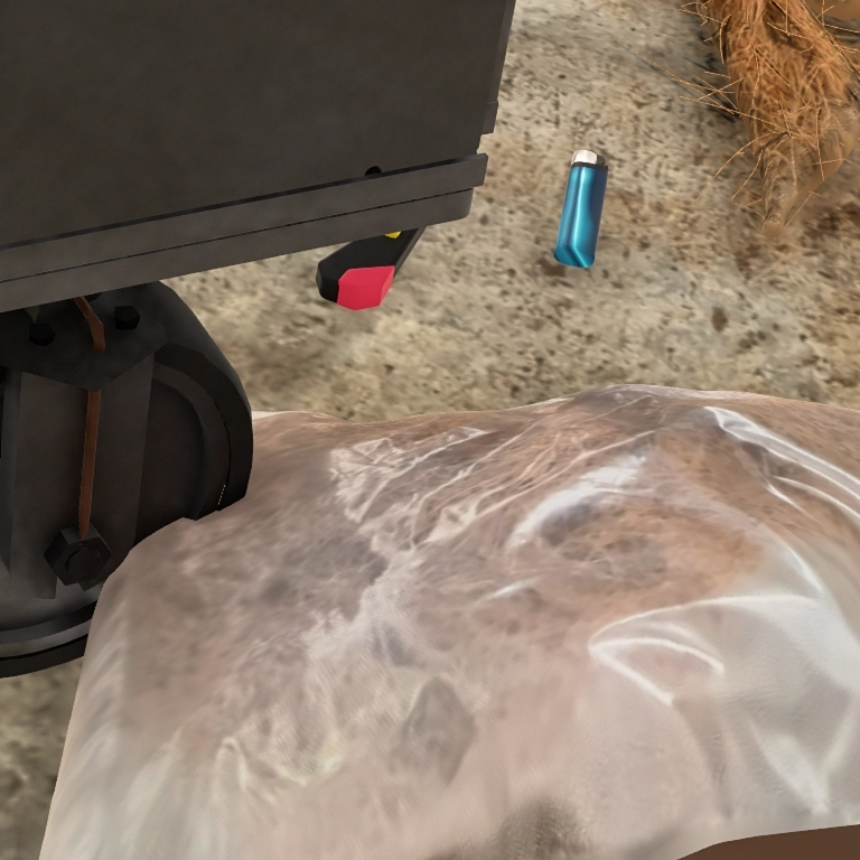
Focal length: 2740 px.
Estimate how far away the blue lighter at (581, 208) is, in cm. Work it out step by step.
Actual size ≈ 1.8 cm
Edge pixels: (563, 205), (602, 212)
Apparent size = √((602 − 563)² + (212 − 205)²) = 40 px
Distance from the camera = focal length × actual size ÷ apparent size = 2740 × 1.8 ÷ 40 = 123.3 cm
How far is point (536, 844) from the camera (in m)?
0.79
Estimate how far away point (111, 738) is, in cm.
83.7
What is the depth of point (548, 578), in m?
0.84
